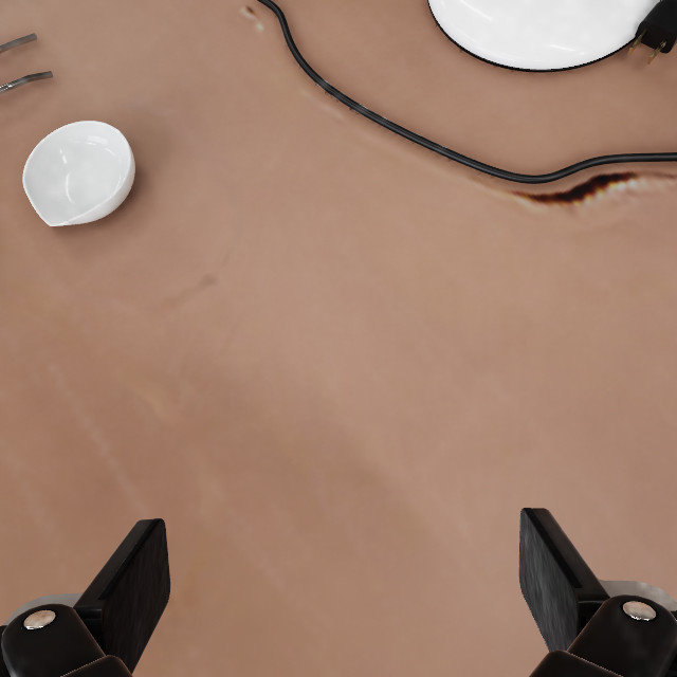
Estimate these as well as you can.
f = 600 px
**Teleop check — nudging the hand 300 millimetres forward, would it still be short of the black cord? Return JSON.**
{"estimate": false}

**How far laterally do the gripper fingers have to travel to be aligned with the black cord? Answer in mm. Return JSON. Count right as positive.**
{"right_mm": 165}

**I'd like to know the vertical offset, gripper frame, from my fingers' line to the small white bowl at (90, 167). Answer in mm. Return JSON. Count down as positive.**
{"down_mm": -117}

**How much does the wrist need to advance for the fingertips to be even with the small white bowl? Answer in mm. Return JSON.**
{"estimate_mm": 241}

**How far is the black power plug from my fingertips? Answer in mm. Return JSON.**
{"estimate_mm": 350}

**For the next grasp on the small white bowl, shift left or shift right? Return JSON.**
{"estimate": "left"}

